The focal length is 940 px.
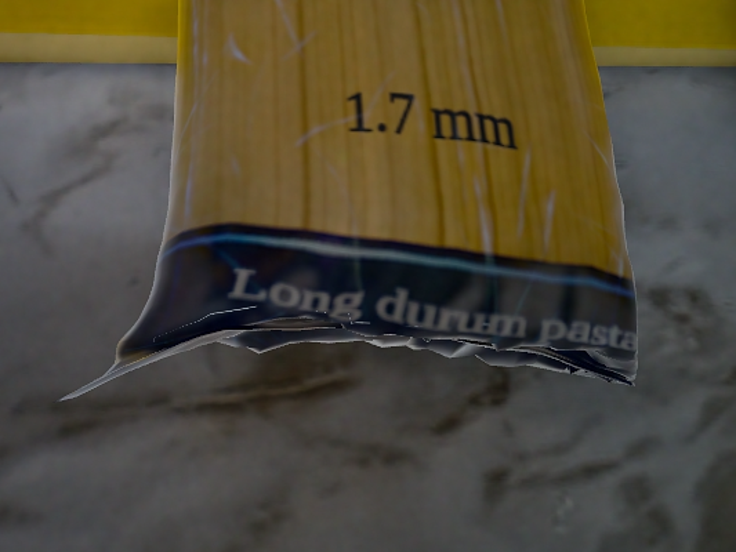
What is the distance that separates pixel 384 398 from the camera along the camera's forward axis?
0.527 feet

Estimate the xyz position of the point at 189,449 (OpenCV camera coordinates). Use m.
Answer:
(-0.030, 0.029, 0.156)

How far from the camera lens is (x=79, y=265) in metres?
0.173

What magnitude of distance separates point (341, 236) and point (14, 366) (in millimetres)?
71

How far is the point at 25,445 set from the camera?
15.6cm

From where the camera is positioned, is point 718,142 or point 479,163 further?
point 718,142

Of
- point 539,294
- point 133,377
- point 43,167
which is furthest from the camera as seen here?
point 43,167

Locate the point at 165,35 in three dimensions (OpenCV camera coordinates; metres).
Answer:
(-0.041, -0.048, 0.188)

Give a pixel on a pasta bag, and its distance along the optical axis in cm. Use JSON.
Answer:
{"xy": [379, 151], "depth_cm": 13.6}

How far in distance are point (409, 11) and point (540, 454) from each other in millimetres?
76

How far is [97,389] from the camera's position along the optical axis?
161 mm

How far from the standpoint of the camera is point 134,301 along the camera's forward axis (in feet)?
0.555

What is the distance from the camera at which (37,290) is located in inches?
6.69

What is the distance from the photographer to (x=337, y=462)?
155 mm

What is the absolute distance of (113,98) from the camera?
0.192 meters

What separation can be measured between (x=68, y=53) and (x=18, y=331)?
0.062 m

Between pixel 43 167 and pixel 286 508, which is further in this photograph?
pixel 43 167

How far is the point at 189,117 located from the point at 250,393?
0.160ft
